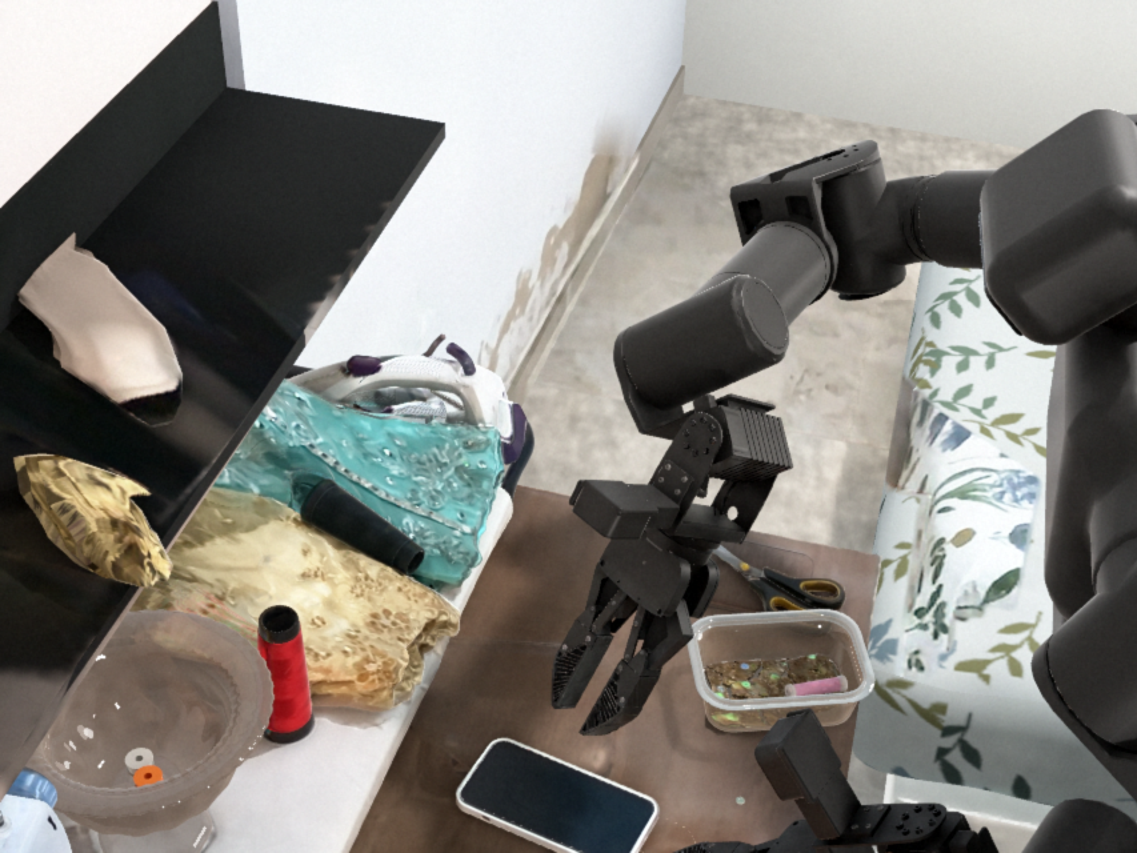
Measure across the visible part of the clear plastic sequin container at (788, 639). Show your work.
Physical span ≈ 15.9 cm
Opposite edges: (693, 675), (871, 665)
Span in pixels = √((871 - 693)² + (675 - 665)²) = 178 px
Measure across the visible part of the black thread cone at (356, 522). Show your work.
Physical span ≈ 11.8 cm
Opposite edges: (307, 494), (422, 560)
Span in pixels = √((422 - 307)² + (560 - 494)²) = 133 px
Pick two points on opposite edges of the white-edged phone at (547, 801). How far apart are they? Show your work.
Physical span ≈ 16.2 cm
Opposite edges: (470, 769), (644, 841)
Span in pixels = √((644 - 470)² + (841 - 769)²) = 188 px
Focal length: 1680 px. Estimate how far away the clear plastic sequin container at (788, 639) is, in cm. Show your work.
Depth = focal length × physical span / span in pixels = 1680 × 15.9 / 178 = 150.1 cm
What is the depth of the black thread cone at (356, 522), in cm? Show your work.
Depth = focal length × physical span / span in pixels = 1680 × 11.8 / 133 = 149.1 cm
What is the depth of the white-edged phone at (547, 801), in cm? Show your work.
Depth = focal length × physical span / span in pixels = 1680 × 16.2 / 188 = 144.8 cm
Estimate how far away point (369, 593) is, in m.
1.47
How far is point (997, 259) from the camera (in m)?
1.02
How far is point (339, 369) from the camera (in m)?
1.67
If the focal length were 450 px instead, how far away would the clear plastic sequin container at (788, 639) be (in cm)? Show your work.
Depth = focal length × physical span / span in pixels = 450 × 15.9 / 178 = 40.2 cm
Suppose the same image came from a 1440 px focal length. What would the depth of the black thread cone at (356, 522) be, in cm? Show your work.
Depth = focal length × physical span / span in pixels = 1440 × 11.8 / 133 = 127.8 cm
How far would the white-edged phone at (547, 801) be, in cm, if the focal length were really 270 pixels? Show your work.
Depth = focal length × physical span / span in pixels = 270 × 16.2 / 188 = 23.3 cm
